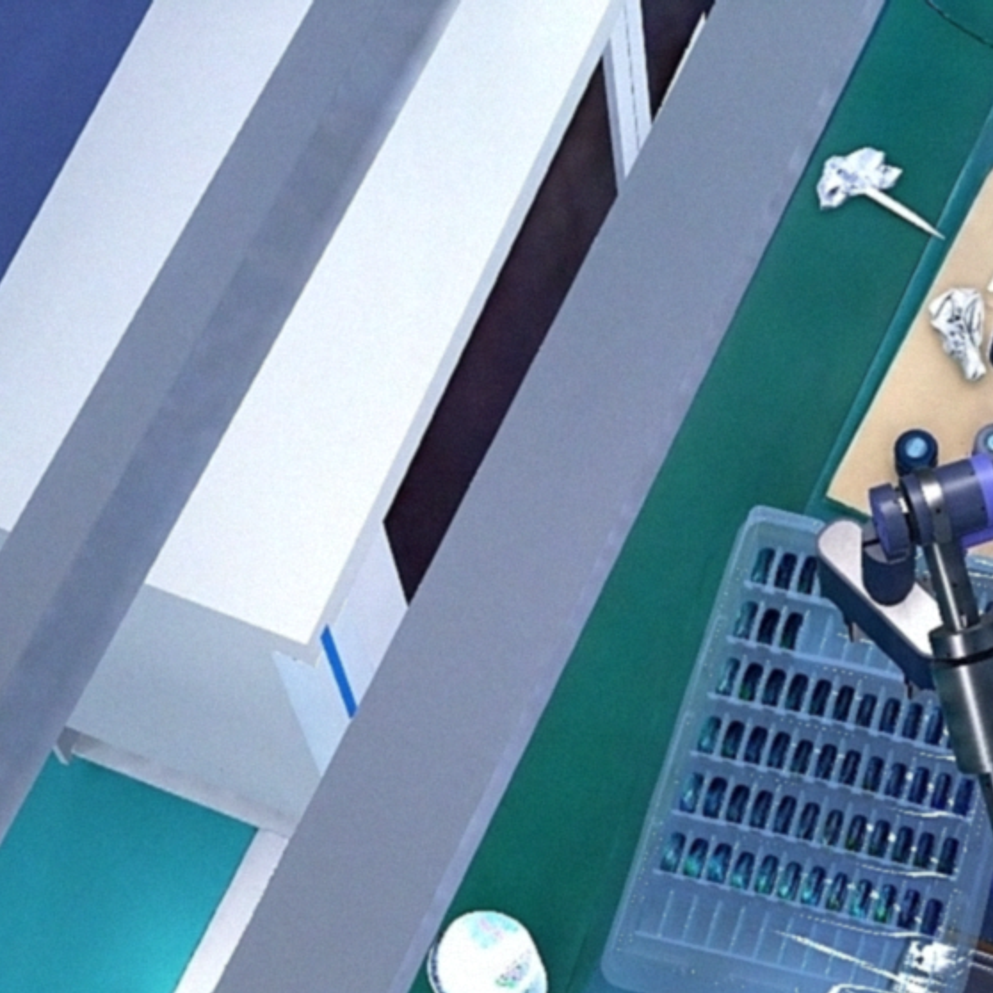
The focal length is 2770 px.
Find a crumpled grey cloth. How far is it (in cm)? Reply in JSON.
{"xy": [831, 187], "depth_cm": 290.3}
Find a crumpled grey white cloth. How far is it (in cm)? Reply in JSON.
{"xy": [945, 314], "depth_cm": 283.9}
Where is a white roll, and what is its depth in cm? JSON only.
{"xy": [493, 990], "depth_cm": 250.4}
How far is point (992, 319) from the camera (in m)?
2.848
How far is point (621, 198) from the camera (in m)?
1.515
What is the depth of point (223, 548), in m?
2.138
